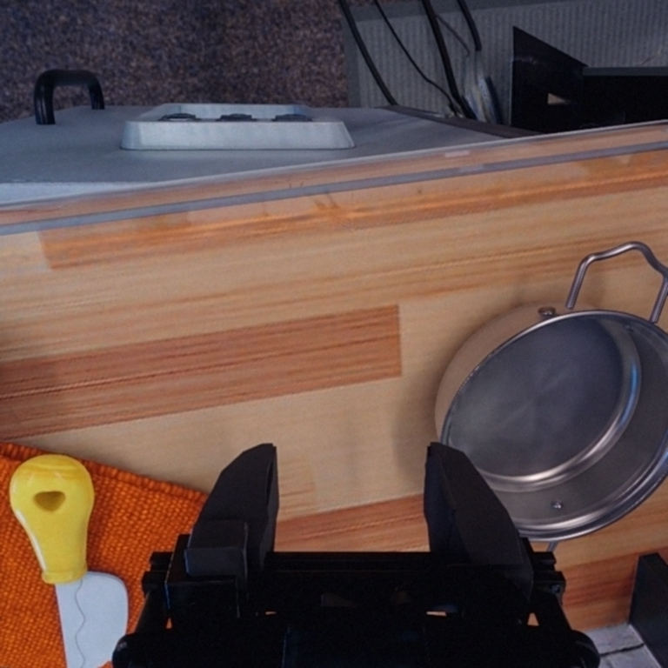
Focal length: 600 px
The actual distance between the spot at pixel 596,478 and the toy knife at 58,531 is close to 21cm.
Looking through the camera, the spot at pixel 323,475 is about 25cm away.
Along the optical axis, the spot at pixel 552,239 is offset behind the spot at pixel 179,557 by 8cm.
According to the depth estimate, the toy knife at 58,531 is 21cm from the camera.
